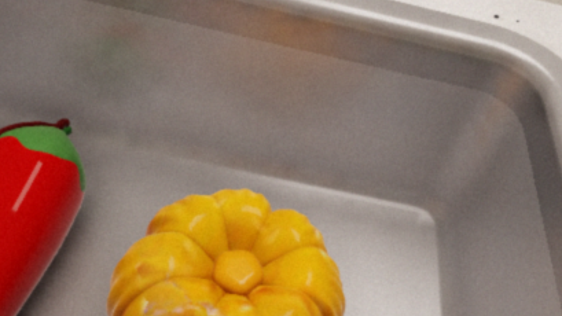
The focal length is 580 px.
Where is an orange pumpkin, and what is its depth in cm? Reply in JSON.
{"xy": [271, 300], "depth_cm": 13.0}
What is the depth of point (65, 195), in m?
0.158
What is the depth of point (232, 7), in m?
0.166
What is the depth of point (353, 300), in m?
0.181
